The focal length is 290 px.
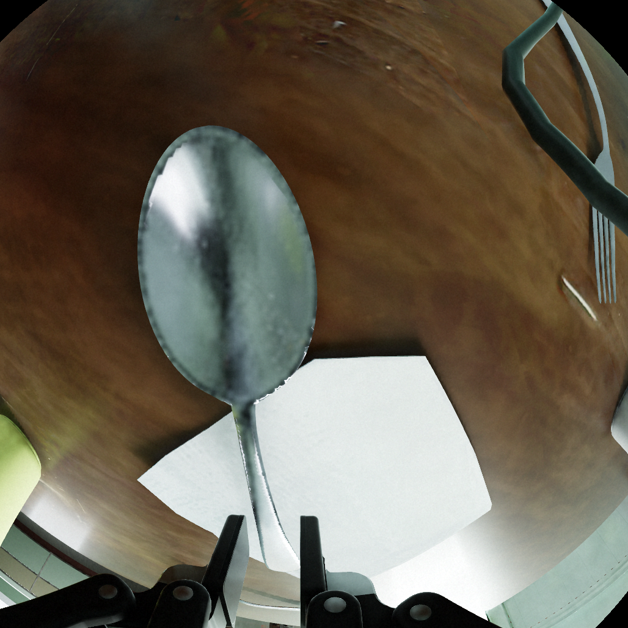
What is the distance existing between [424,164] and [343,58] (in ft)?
0.159

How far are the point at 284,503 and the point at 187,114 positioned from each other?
16.7 cm

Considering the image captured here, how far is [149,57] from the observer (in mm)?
67

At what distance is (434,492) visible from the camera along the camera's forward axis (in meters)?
0.126

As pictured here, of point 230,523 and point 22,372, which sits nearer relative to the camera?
point 230,523

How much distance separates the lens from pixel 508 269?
97mm

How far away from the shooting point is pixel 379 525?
0.420 ft

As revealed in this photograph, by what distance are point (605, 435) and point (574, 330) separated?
149mm

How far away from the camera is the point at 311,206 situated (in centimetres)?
8.9

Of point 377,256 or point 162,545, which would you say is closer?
point 377,256

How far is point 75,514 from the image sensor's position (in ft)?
0.432

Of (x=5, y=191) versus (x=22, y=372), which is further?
(x=22, y=372)

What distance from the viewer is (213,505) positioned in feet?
0.365

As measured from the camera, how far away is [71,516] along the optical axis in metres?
0.133

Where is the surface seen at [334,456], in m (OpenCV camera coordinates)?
(0.009, 0.061, 0.113)

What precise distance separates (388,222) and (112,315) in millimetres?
108

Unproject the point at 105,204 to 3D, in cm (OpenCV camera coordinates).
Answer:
(-7.6, -4.3, 8.2)
